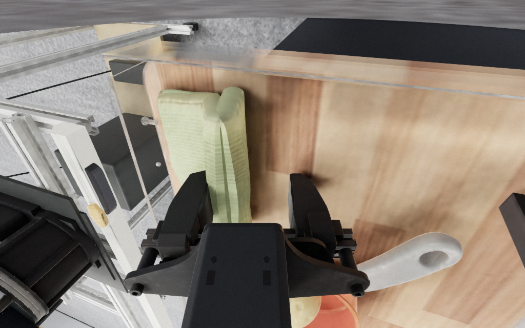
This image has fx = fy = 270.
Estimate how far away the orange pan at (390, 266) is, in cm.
13.9
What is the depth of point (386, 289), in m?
0.20
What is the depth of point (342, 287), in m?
0.11
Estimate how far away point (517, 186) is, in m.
0.12
